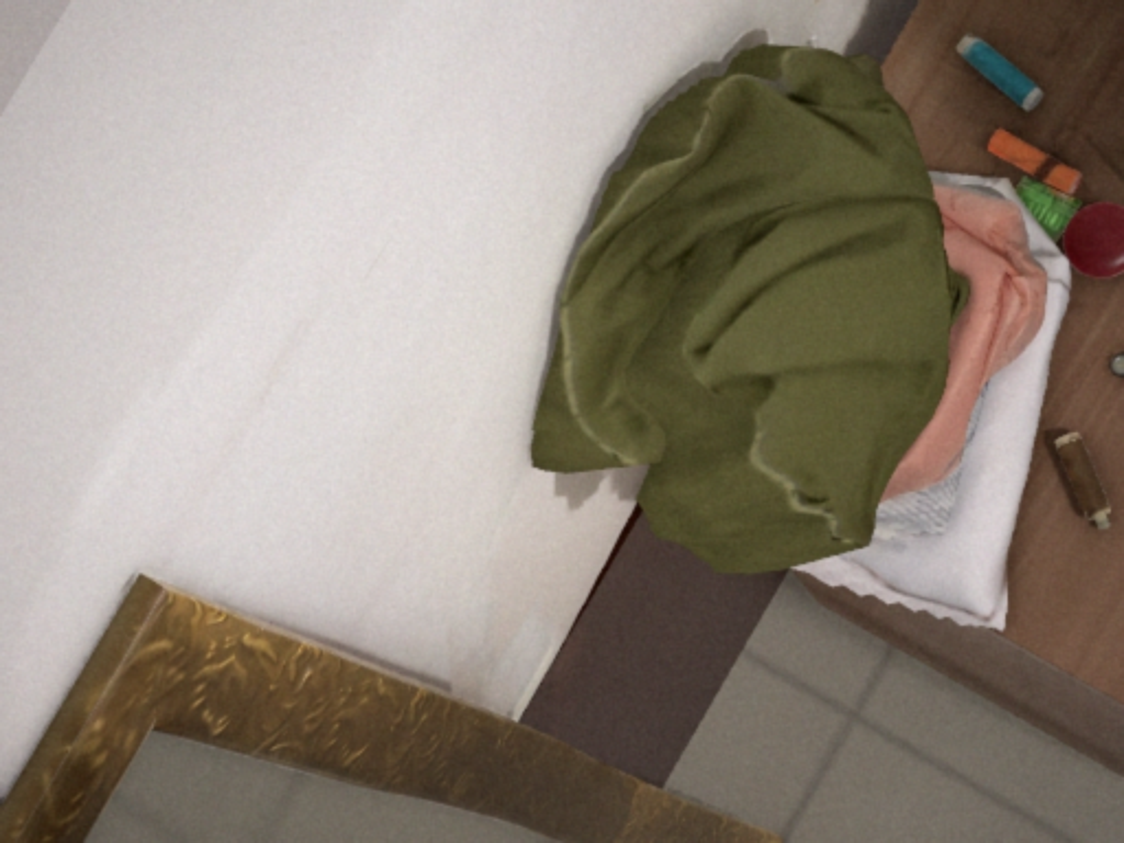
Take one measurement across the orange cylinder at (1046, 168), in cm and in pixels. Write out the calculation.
True size ≈ 6.0 cm
Opposite edges: (991, 138), (1077, 185)
Size in pixels = √((1077 − 991)² + (185 − 138)²) = 98 px
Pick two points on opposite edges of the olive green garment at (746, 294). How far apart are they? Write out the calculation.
True size ≈ 21.4 cm
Opposite edges: (592, 226), (945, 381)
Size in pixels = √((945 − 592)² + (381 − 226)²) = 386 px
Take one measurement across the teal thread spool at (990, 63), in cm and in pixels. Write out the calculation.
True size ≈ 6.2 cm
Opposite edges: (961, 39), (1037, 103)
Size in pixels = √((1037 − 961)² + (103 − 39)²) = 99 px
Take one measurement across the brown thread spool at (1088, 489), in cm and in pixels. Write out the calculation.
True size ≈ 6.0 cm
Opposite edges: (1065, 434), (1105, 529)
Size in pixels = √((1105 − 1065)² + (529 − 434)²) = 103 px
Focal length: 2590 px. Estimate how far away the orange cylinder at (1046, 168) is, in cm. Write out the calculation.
Distance = focal length × true size / size in pixels = 2590 × 6.0 / 98 = 158.6 cm
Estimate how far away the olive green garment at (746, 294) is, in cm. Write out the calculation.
Distance = focal length × true size / size in pixels = 2590 × 21.4 / 386 = 143.6 cm
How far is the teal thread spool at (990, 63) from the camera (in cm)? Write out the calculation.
Distance = focal length × true size / size in pixels = 2590 × 6.2 / 99 = 162.2 cm
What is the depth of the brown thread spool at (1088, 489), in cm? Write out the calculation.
Distance = focal length × true size / size in pixels = 2590 × 6.0 / 103 = 150.9 cm
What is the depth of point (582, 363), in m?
1.409
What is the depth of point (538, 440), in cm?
146.4
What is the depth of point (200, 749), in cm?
118.7
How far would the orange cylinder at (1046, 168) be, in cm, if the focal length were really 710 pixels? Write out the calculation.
Distance = focal length × true size / size in pixels = 710 × 6.0 / 98 = 43.5 cm
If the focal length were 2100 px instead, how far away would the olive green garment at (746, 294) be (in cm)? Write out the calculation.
Distance = focal length × true size / size in pixels = 2100 × 21.4 / 386 = 116.4 cm
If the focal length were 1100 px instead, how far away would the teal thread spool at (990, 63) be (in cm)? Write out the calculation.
Distance = focal length × true size / size in pixels = 1100 × 6.2 / 99 = 68.9 cm
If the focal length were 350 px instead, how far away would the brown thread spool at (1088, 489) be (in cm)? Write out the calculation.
Distance = focal length × true size / size in pixels = 350 × 6.0 / 103 = 20.4 cm
